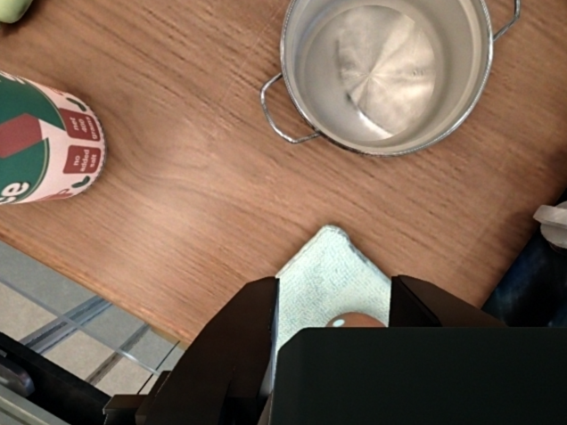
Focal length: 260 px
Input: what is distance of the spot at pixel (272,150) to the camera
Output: 160 millimetres
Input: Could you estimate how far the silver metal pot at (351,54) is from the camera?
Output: 145 millimetres
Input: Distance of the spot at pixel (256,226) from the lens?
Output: 168 millimetres
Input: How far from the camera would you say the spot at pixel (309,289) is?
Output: 161 millimetres
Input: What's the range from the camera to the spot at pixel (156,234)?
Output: 174 millimetres
